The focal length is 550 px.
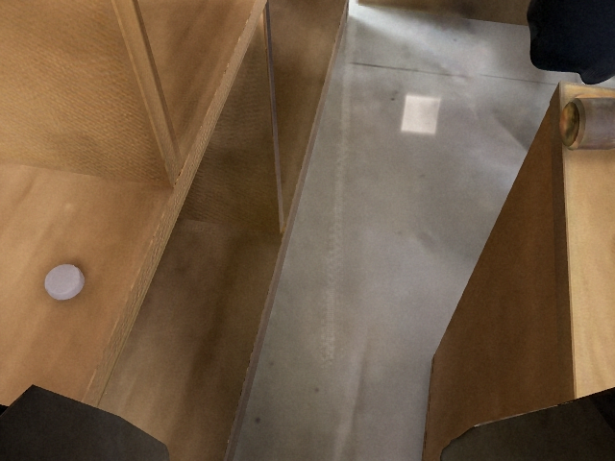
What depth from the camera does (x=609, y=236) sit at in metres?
0.256

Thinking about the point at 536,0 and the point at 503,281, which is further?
the point at 536,0

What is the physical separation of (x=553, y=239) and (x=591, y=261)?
3.2 centimetres

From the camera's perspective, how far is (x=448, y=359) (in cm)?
54.9

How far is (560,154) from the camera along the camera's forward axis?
0.949ft

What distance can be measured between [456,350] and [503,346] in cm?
17.2

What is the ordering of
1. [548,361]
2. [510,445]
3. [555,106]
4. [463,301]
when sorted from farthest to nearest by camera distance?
[463,301]
[555,106]
[548,361]
[510,445]

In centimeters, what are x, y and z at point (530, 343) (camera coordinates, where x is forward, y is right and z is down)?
(28.5, 11.7, 5.9)

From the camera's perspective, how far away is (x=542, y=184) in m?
0.317

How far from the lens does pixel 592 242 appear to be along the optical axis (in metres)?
0.254

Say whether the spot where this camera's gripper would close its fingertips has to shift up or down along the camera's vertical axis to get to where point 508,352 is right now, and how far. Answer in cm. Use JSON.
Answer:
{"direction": "down", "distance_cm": 3.7}

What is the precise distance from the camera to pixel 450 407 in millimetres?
490

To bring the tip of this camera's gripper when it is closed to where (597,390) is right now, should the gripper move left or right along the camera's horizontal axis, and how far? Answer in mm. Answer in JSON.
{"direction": "right", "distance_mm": 116}

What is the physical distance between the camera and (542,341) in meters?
0.267

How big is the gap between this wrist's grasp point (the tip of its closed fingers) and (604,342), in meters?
0.180

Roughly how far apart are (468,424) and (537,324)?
15.5cm

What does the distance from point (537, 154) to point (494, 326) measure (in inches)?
4.69

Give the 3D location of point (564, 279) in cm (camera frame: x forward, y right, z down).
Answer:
(24.9, 11.7, 2.3)

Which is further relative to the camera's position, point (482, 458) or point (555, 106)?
point (555, 106)

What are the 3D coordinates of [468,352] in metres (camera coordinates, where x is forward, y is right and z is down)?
(0.450, 0.133, 0.101)

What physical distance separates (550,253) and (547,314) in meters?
0.033

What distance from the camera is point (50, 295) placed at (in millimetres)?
262

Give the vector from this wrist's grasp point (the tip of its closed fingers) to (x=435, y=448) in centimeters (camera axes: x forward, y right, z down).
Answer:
(43.2, 12.6, 17.5)

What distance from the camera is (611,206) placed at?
0.872ft

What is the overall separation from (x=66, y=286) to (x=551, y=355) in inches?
8.98

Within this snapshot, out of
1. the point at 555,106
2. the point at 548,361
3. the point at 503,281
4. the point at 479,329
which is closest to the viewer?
the point at 548,361

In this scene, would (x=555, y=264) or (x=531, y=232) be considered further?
(x=531, y=232)
